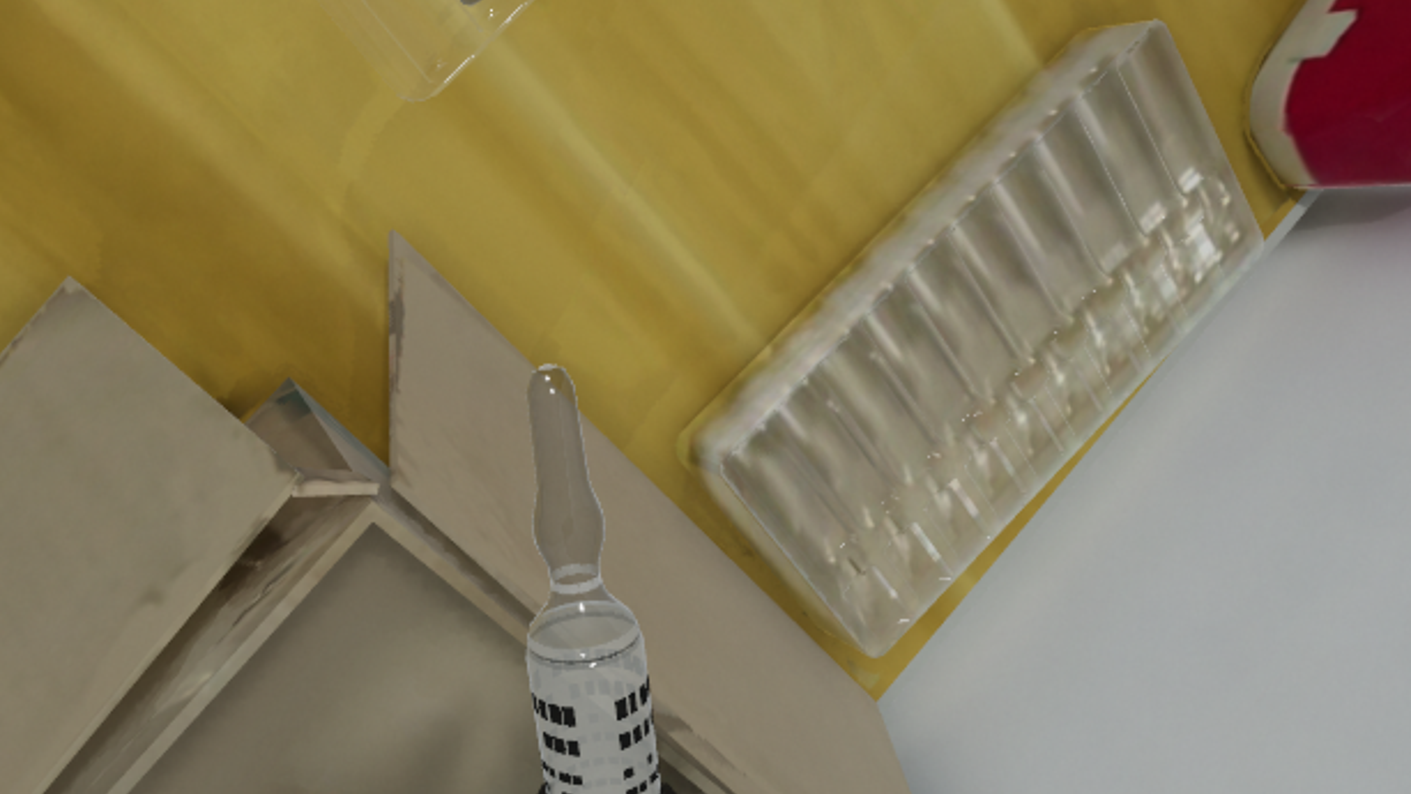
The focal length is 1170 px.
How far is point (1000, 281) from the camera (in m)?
0.378
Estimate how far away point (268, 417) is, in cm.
31.3
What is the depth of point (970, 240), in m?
0.370
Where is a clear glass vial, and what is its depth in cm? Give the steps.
Pixel: (581, 661)
Opposite edges: (527, 667), (644, 652)
Apparent size = √((644 − 527)² + (667 − 652)²) = 118 px
True size ≈ 1.7 cm
Distance from the camera = focal length × true size ÷ apparent size = 1170 × 1.7 ÷ 118 = 16.9 cm
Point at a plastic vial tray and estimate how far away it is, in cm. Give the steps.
Pixel: (1078, 281)
Opposite edges: (764, 561), (1206, 115)
Apparent size = √((1206 − 764)² + (561 − 115)²) = 628 px
True size ≈ 21.1 cm
Distance from the camera = focal length × true size ÷ apparent size = 1170 × 21.1 ÷ 628 = 39.3 cm
